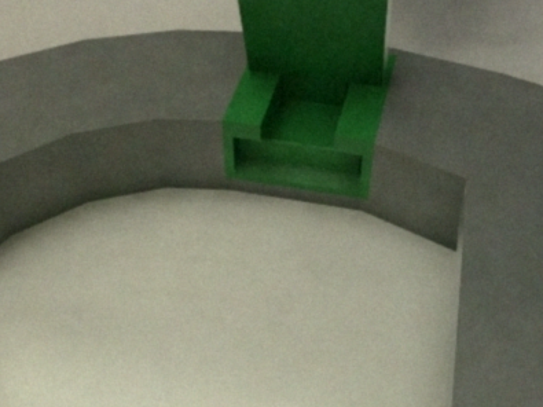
What is the true 3D distance from the point at <298, 318> to the point at <146, 274>?
Answer:
About 2.7 cm.
how far is it the point at <316, 77> to the green bracket @ <318, 14>
Answer:
About 1.6 cm.
Measure the point at <62, 164> to the point at <63, 312>, straight line.
Answer:
About 2.7 cm.
Give me the depth of the green bracket @ <318, 14>.
Answer:
About 13.1 cm.
